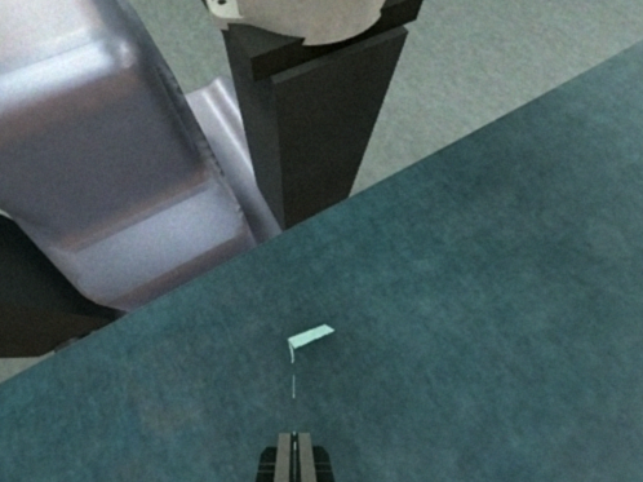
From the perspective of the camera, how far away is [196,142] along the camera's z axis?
34.9cm

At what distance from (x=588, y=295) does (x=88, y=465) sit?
1.027 feet

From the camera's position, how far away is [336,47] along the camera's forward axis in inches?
10.24

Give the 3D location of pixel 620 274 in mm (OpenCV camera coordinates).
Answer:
(191, 24, 203)

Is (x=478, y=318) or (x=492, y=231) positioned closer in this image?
(x=478, y=318)

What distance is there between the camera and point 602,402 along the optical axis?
171 millimetres

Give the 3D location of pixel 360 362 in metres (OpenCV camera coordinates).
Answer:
(0.021, 0.073, 0.163)

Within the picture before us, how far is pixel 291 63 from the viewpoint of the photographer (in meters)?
0.25

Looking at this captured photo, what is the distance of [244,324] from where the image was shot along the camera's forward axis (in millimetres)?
163

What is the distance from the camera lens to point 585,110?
25.8 centimetres

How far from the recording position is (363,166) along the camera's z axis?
3.627ft

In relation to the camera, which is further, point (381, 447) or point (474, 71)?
point (474, 71)

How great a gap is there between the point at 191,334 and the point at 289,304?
0.06 meters

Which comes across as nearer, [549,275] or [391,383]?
[391,383]

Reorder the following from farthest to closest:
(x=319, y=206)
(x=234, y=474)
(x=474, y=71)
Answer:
(x=474, y=71), (x=319, y=206), (x=234, y=474)

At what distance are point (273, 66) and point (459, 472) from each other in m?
0.31

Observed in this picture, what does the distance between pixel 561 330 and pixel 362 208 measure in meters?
0.14

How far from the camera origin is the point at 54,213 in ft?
0.89

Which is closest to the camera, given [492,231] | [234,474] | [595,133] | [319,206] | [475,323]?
[234,474]

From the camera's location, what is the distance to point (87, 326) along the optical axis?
422 millimetres

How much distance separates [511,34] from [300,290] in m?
1.85

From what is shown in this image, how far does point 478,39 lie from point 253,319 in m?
1.77

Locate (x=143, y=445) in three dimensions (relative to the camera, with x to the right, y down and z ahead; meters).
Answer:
(-0.099, 0.112, 0.133)
